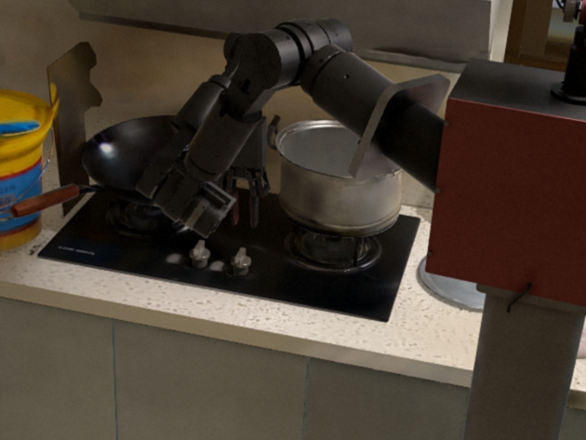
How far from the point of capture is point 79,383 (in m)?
2.218

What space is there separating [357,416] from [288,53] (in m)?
0.826

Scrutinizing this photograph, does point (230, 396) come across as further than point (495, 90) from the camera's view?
Yes

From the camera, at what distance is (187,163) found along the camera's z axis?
5.636 feet

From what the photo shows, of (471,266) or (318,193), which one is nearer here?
(471,266)

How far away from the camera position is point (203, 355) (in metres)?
2.102

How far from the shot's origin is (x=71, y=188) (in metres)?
2.129

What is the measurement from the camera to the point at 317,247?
7.279 ft

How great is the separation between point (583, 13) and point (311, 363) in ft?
3.083

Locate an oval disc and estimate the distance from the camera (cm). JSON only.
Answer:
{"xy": [7, 127], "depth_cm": 207.9}

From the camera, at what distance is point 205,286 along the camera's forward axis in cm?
211.6

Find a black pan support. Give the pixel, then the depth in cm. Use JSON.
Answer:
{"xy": [294, 228], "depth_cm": 218.6}

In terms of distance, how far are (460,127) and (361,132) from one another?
17.9cm

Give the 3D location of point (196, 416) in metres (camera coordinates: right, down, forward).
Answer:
(-0.196, 0.400, 2.179)

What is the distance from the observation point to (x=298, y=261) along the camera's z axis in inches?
86.75

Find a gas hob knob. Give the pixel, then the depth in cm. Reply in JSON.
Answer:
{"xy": [245, 261], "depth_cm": 214.9}

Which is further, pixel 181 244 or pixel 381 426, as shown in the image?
pixel 181 244

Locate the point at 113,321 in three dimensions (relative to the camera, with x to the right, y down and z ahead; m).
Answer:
(-0.357, 0.201, 2.124)

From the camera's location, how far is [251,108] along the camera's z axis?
1613mm

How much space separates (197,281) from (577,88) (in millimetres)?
973
